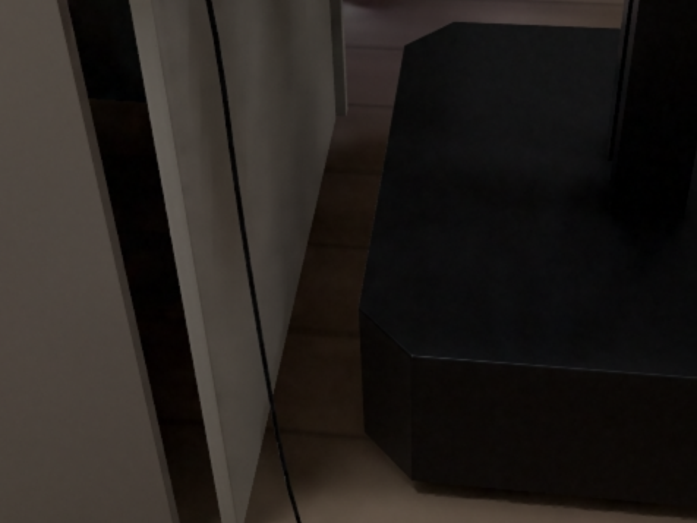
**Tell me the distance from the viewpoint to point column 652, row 292. Use m.**
1.31 metres

**What's the distance to point column 542, row 453 from the camera position, in m?**
1.34 metres

**Depth reading at point column 609, row 331, in m?**
1.27 metres

**Tell me the distance from the camera to point column 92, row 481. Use m.**
1.29 metres

**What is the depth value of point column 138, row 368, in m?**
1.16 metres

**For this image, is point column 479, row 205 less than 0.76 metres away from the camera? (yes/no)**
No

